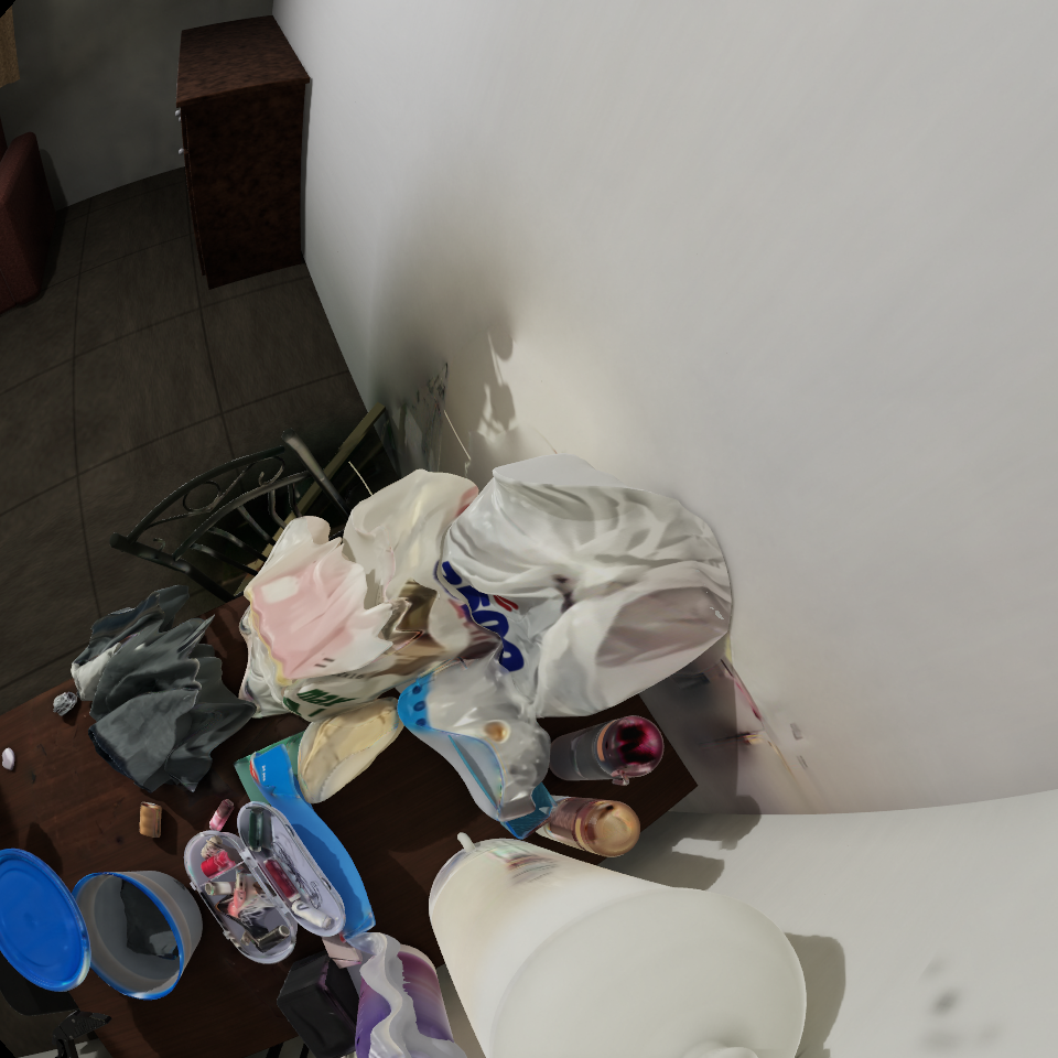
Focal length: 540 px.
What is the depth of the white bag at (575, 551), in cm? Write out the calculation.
Actual size ≈ 30.3 cm
Endpoints: (518, 461), (659, 681)
Size in pixels = √((659 − 518)² + (681 − 461)²) = 261 px
Depth = focal length × actual size ÷ size in pixels = 540 × 30.3 ÷ 261 = 62.7 cm
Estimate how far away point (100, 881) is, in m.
0.379
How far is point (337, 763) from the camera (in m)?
0.597
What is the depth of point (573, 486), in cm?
59.7
